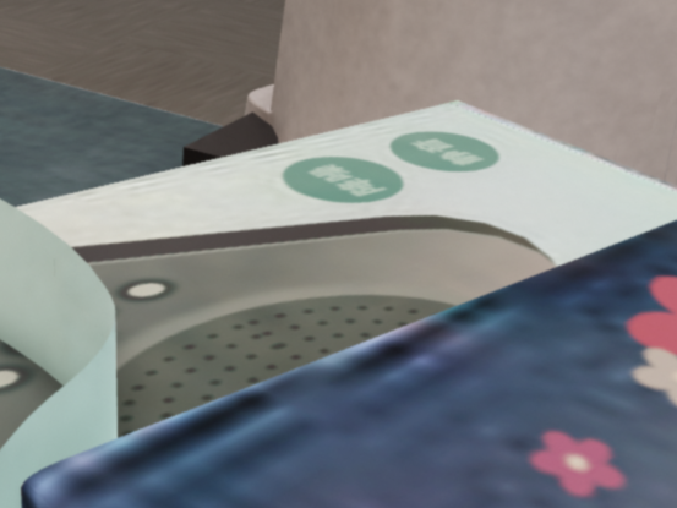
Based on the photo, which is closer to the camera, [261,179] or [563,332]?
[563,332]

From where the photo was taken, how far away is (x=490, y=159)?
23.9 cm

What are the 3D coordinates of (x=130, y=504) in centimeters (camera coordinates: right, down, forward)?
(-1.2, 1.5, 8.0)

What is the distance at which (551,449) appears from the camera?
0.089 metres

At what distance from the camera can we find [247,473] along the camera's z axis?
8.4 centimetres

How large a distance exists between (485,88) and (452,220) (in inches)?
8.74

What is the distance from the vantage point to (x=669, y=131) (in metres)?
0.445

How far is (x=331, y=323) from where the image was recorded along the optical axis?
0.588ft

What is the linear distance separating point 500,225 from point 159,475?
0.136m

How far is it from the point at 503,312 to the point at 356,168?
125 mm

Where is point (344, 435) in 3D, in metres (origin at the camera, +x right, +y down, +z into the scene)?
(0.000, 0.012, 0.089)

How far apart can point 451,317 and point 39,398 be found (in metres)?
0.068

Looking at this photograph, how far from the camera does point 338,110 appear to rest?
0.455 m

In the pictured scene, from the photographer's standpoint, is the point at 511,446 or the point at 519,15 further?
the point at 519,15

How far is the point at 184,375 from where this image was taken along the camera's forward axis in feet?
0.539

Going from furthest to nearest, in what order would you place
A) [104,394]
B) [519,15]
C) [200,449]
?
[519,15]
[104,394]
[200,449]

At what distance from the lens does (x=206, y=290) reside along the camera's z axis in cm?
18.5
